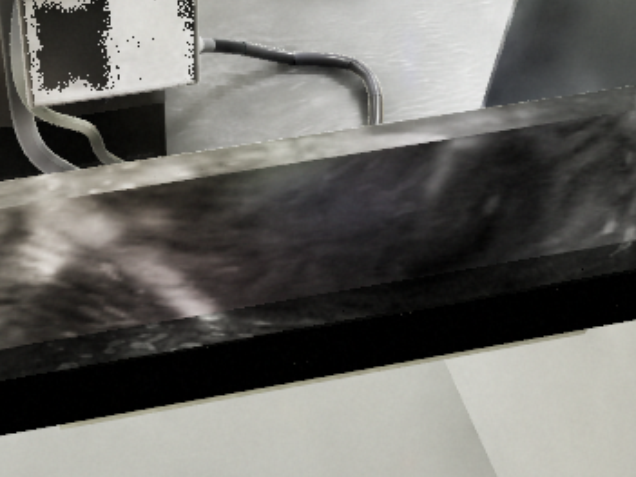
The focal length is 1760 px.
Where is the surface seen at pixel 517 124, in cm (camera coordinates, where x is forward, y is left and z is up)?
(80.5, -9.1, 5.2)

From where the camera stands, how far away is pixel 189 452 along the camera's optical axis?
1.39 meters

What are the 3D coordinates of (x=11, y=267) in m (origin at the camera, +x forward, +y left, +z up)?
(0.801, 0.139, -0.013)

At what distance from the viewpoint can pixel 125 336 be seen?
2.760ft

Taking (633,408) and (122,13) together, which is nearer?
(122,13)

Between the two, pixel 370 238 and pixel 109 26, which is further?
pixel 370 238

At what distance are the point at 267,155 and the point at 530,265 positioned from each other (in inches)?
6.81

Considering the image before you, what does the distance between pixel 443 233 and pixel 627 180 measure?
96 millimetres

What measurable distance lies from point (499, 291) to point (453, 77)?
0.577 ft

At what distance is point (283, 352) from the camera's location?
2.808 ft

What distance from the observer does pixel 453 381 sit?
1459 millimetres

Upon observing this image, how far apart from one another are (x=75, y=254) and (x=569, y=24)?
0.886ft

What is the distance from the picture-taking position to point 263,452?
4.581 ft

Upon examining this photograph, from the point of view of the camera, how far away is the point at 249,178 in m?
0.80

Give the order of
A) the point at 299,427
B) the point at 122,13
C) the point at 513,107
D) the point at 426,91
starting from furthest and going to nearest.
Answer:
1. the point at 299,427
2. the point at 426,91
3. the point at 513,107
4. the point at 122,13

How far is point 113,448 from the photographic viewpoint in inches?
54.89

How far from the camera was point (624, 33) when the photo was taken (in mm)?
891

